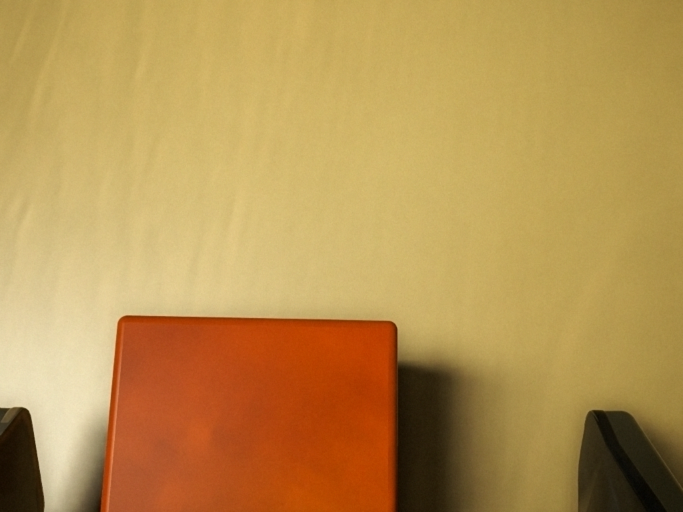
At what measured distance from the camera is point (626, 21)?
0.167 meters

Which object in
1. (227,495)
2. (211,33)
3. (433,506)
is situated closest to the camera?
(227,495)

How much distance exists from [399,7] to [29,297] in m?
0.095

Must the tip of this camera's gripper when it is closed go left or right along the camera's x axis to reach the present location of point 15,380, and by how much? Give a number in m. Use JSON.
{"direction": "left", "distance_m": 0.055}

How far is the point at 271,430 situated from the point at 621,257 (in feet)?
0.271

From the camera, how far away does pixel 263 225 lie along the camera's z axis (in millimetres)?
154

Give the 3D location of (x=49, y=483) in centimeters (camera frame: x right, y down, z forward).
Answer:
(-5.2, 4.1, 14.1)

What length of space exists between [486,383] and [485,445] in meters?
0.011

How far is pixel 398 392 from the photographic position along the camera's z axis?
5.74 inches

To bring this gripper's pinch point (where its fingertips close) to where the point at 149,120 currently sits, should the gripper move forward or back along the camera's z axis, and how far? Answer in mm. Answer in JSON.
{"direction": "forward", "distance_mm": 22}

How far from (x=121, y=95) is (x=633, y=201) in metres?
0.105

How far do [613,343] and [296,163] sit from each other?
70 millimetres

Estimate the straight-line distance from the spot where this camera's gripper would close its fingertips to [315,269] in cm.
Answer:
3.0

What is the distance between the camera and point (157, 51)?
0.540ft

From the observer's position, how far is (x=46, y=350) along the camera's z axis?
14.8 centimetres

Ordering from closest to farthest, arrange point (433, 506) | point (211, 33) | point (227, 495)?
point (227, 495)
point (433, 506)
point (211, 33)

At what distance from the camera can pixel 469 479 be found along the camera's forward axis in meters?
0.142

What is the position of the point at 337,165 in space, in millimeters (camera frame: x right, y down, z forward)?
(-1, -18, 158)

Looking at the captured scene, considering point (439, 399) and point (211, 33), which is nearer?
point (439, 399)

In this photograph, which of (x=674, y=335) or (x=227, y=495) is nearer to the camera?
(x=227, y=495)

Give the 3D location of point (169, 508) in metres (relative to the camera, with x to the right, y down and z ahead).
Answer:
(-0.022, 0.033, 0.103)

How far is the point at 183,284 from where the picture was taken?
15.1 centimetres

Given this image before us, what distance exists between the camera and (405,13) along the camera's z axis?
6.58 inches

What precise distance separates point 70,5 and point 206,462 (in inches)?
4.30

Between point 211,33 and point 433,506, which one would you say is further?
point 211,33

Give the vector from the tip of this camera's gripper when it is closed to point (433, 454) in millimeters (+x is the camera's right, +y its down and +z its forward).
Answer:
(22, 7, 5)

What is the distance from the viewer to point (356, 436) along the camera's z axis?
10.5 centimetres
